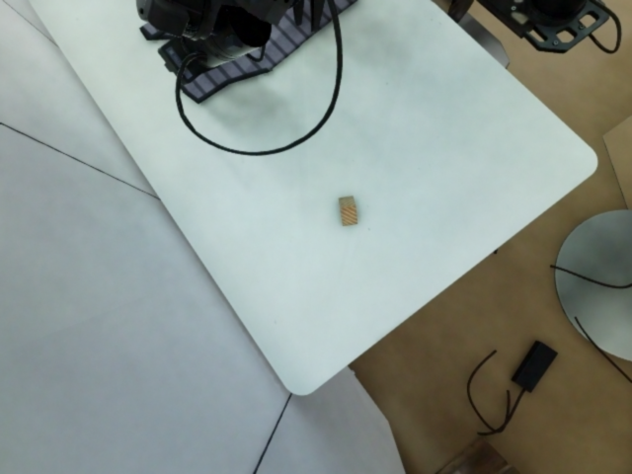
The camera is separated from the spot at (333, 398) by 651 mm.
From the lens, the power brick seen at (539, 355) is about 1053 mm away.
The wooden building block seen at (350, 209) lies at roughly 449 mm from the camera.
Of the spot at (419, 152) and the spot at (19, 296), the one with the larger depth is the spot at (419, 152).
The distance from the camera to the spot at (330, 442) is 467 mm.
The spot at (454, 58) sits 497 mm from the camera.
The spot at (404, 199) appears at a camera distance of 465 mm.
